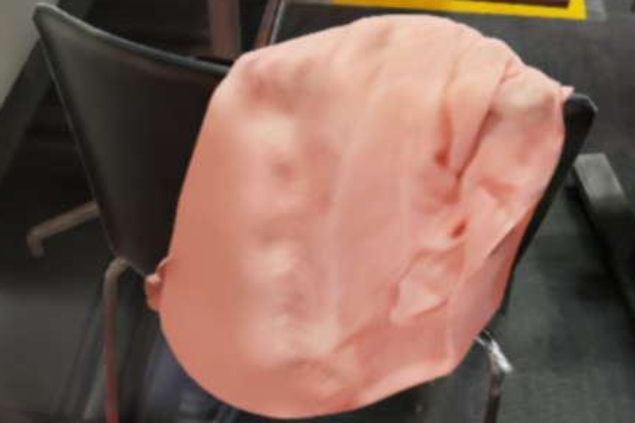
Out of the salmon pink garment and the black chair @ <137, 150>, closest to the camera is the salmon pink garment.
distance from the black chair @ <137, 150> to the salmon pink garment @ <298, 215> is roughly 200 mm
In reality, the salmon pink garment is 272 mm wide.
